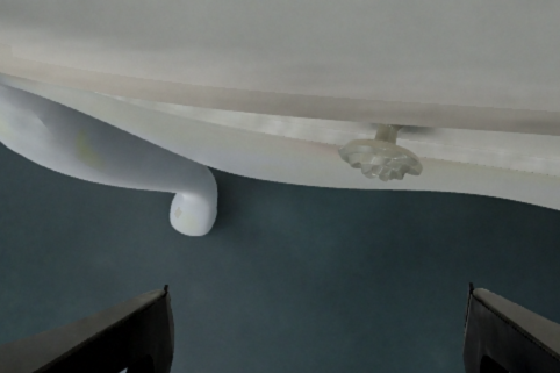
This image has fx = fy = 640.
does the tool need to go right to center on point (108, 65)
Answer yes or no.
no
To aim the TCP right at point (108, 65), is that up or down in the image?
up
How far forward of the tool tip is point (108, 65), along the tool axis? In centimeters, please. Number only.
1.8
Sideways distance, fingertips to point (524, 18)? In centimeters, please. Number only. Count left as positive.
-4.3
Point (426, 65) is how far from the camera? In centimeters, please. Number only.
13.4
How much up or down, in gripper terms, separates the jaws' aim from point (524, 18)? In centimeters, please. Number only. Count up as positive.
+6.5
Find the left/right offset of point (426, 65) relative to the tips of the gripper. In centimeters, please. Number only. Positive means left.
-2.3
